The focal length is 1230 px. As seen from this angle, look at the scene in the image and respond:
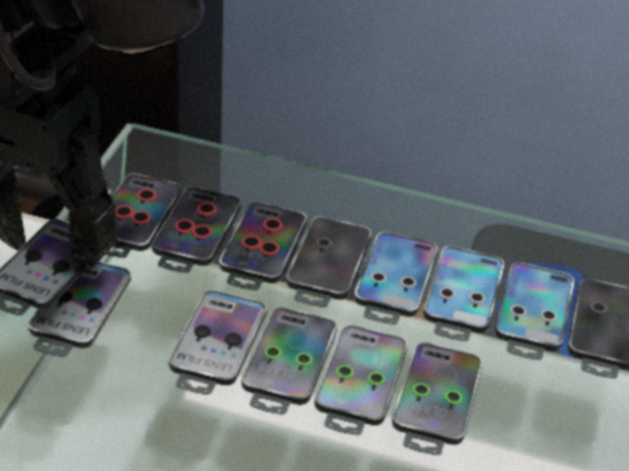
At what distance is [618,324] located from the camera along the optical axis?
101.4 cm

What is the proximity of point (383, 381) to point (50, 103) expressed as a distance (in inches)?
12.86

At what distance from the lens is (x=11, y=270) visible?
966mm

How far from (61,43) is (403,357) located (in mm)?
357

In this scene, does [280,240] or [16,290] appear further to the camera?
[280,240]

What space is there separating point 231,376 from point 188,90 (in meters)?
0.671

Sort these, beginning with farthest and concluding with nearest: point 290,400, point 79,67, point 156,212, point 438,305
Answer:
point 79,67 > point 156,212 > point 438,305 > point 290,400

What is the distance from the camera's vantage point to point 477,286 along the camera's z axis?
1.038m

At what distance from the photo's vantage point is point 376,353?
0.971m

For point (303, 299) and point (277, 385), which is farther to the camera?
point (303, 299)

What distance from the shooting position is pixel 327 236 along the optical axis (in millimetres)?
1076

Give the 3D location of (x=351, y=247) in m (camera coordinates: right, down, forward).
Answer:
(0.032, 0.011, 1.067)

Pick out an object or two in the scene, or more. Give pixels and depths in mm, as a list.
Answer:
- blue shiny packet (454,299): 1024 mm

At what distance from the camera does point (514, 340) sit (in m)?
0.996

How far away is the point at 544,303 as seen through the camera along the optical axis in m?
1.027

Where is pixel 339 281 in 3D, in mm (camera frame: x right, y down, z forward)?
(21, 38, 1033)

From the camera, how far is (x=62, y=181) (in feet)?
2.943

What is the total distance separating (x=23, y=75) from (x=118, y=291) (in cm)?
26.6
